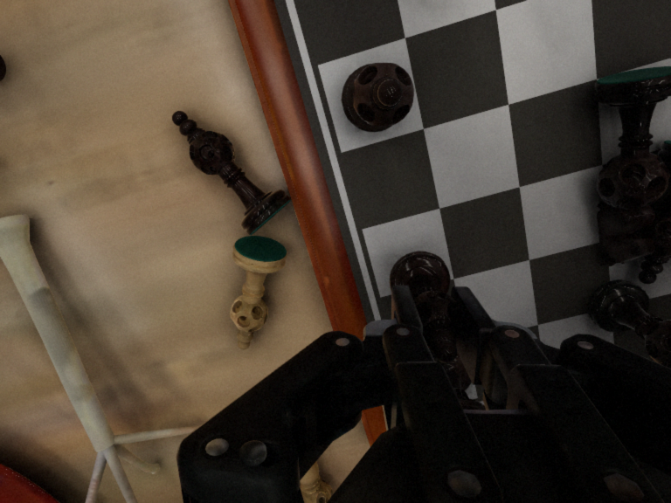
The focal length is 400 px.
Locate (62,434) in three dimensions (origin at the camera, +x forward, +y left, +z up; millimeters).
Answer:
(273, 185, -124)

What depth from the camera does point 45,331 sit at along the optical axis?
0.712 ft

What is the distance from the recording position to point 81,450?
278 millimetres

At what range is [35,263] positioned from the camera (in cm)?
21.8

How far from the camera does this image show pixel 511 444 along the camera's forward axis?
82 millimetres

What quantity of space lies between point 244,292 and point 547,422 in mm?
169

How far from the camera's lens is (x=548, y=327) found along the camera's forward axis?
0.222 metres

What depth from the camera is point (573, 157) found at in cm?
19.2

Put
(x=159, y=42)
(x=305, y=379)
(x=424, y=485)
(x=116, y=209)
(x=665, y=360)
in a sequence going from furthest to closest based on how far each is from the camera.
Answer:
(x=116, y=209)
(x=159, y=42)
(x=665, y=360)
(x=305, y=379)
(x=424, y=485)

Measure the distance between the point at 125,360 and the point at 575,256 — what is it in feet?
0.881

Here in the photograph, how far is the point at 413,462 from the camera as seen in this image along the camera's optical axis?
0.257 ft

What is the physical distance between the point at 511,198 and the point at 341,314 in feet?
0.350

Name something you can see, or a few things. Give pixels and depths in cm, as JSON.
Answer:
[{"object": "small white tripod", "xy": [55, 331], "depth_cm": 21.9}]

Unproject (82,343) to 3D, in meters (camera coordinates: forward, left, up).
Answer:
(0.250, 0.157, -0.057)

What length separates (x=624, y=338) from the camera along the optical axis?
0.224m

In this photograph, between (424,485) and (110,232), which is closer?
(424,485)

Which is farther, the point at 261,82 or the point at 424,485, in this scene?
the point at 261,82

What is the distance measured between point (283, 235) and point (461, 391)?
125 millimetres
